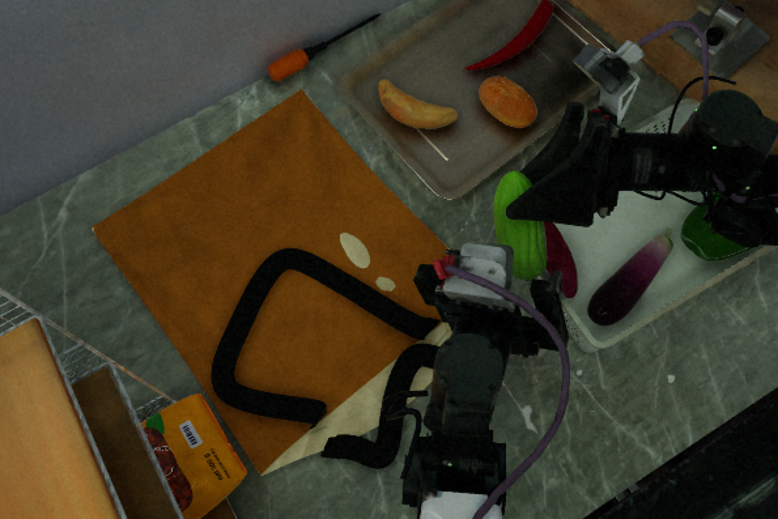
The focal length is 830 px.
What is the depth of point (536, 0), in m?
1.220
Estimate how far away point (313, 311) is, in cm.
104.1
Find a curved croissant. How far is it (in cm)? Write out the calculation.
Position in the image: (391, 94)
Edge pixels: (379, 94), (448, 125)
Size in pixels = √((448 - 379)² + (125 - 94)²) = 76 px
Real size ≈ 10.2 cm
Distance = focal length × real size / size in pixels = 830 × 10.2 / 76 = 111.4 cm
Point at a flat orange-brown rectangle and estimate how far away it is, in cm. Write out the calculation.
Position in the image: (296, 368)
Edge pixels: (209, 150), (402, 431)
Size in pixels = √((402 - 209)² + (431 - 150)²) = 341 px
Real size ≈ 45.2 cm
Distance = focal length × real size / size in pixels = 830 × 45.2 / 341 = 110.0 cm
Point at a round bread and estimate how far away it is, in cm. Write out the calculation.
Position in the image: (519, 102)
Edge pixels: (485, 79), (530, 123)
Size in pixels = √((530 - 485)² + (123 - 79)²) = 63 px
Real size ≈ 8.5 cm
Distance = focal length × real size / size in pixels = 830 × 8.5 / 63 = 112.0 cm
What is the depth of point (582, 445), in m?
0.965
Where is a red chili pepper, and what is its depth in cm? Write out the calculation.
Position in the image: (532, 25)
Edge pixels: (483, 69), (552, 7)
Size in pixels = √((552 - 483)² + (69 - 7)²) = 93 px
Real size ≈ 13.6 cm
Distance = focal length × real size / size in pixels = 830 × 13.6 / 93 = 121.4 cm
